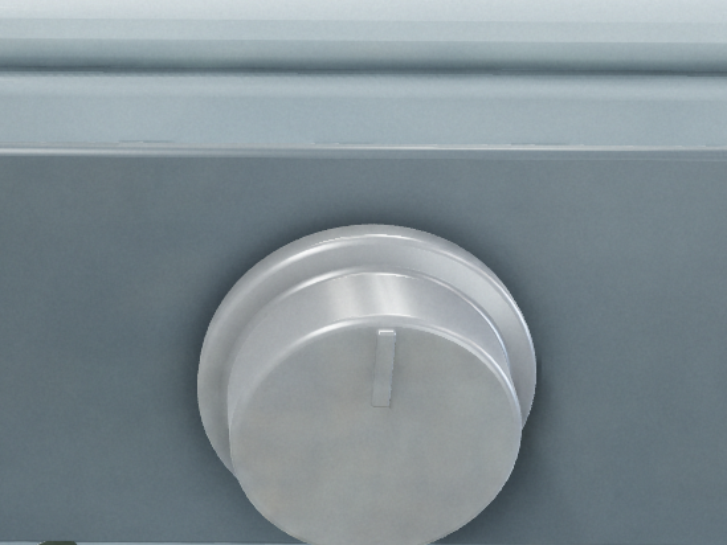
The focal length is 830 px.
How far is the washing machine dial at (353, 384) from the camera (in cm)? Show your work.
Real size: about 4.4 cm
Opposite edges: (204, 341), (521, 432)
Size in pixels = sqrt((521 - 204)^2 + (432 - 341)^2) = 330 px
Depth = focal length * real size / size in pixels = 830 * 4.4 / 330 = 11.1 cm
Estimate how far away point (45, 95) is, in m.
0.11
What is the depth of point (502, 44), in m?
0.10
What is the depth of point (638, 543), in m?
0.14
